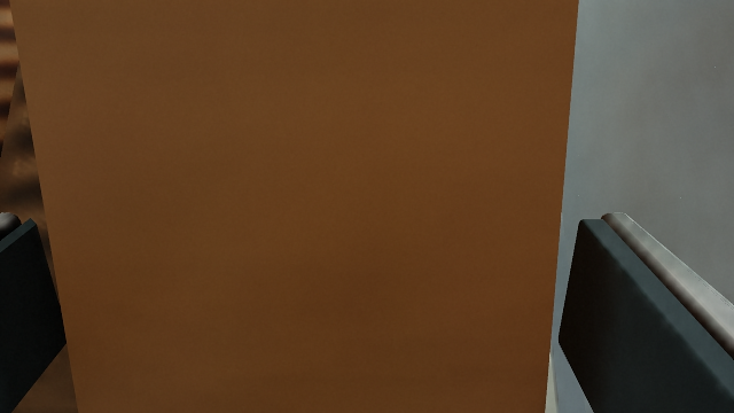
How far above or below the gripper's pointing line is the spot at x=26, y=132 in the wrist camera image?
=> 0.2 centimetres up
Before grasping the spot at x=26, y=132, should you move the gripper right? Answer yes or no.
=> no
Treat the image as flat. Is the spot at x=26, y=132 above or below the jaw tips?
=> above
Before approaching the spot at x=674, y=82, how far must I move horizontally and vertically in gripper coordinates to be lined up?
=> 20.3 centimetres right / 2.5 centimetres down
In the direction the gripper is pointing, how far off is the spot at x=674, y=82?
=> 27.3 centimetres
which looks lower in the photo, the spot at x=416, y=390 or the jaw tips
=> the spot at x=416, y=390
